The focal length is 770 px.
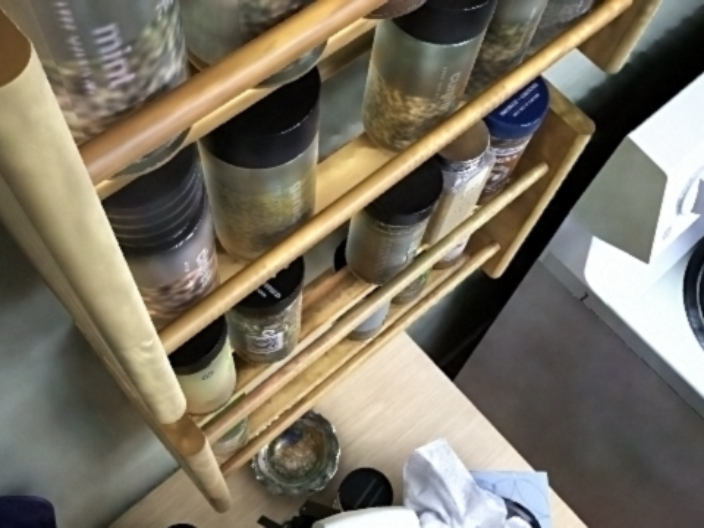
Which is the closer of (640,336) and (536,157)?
(536,157)

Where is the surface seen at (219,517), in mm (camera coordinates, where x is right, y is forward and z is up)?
(-132, 776, -253)

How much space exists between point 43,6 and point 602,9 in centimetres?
30.6

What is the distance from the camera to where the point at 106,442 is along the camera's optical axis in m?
0.60

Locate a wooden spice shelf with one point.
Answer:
[74,248]

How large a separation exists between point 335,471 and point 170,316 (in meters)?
0.50

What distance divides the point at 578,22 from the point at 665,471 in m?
0.83

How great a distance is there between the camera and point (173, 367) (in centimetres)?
38.9

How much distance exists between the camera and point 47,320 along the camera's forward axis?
396mm

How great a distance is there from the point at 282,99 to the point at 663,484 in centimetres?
98.4

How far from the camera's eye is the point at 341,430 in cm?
82.3

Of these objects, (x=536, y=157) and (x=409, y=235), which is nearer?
(x=409, y=235)

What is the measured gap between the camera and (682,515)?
1070 mm

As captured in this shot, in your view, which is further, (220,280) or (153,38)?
(220,280)

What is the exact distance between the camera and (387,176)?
13.21 inches

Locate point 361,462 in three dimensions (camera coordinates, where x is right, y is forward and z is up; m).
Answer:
(0.010, 0.810, -0.208)

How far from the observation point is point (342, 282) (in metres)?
0.53

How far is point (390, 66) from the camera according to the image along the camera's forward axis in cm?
33.4
